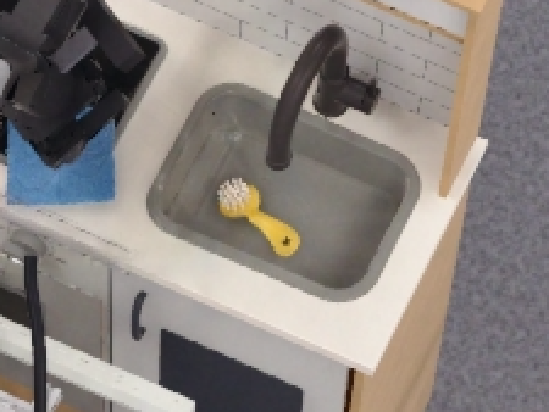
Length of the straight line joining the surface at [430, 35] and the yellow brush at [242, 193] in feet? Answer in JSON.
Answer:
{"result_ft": 0.9}
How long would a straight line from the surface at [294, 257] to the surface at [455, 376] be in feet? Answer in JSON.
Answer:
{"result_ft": 2.1}
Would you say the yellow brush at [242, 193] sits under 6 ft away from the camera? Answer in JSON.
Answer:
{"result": false}
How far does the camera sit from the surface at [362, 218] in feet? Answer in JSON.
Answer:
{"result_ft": 12.5}
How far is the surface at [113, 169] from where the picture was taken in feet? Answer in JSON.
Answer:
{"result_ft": 12.3}
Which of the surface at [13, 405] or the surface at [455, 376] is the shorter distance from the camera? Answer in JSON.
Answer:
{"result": "surface at [13, 405]"}
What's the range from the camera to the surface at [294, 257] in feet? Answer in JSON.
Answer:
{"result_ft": 12.4}
